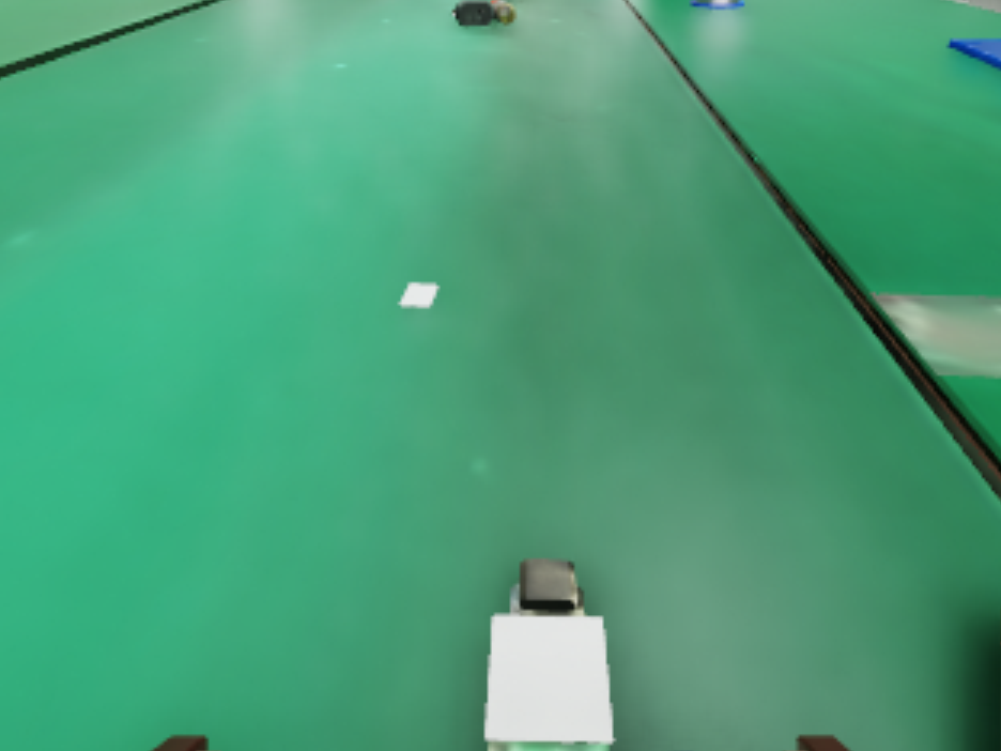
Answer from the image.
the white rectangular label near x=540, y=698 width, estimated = 17 millimeters
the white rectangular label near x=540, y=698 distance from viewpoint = 89 millimeters
